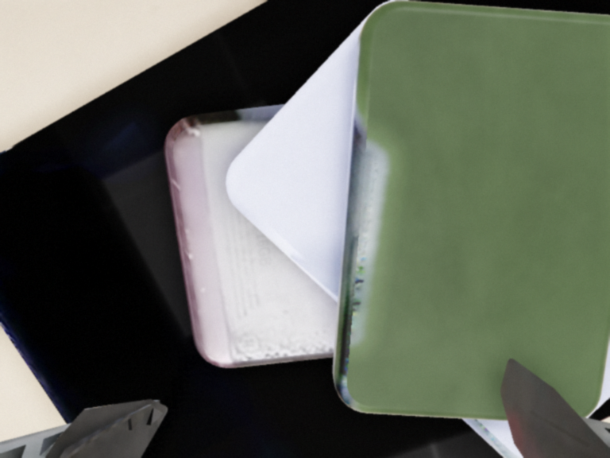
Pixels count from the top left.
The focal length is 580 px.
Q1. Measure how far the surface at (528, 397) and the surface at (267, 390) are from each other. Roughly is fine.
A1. 0.08 meters

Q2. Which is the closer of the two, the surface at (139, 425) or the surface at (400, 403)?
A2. the surface at (139, 425)

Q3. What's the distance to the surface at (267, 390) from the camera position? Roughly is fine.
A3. 0.17 meters

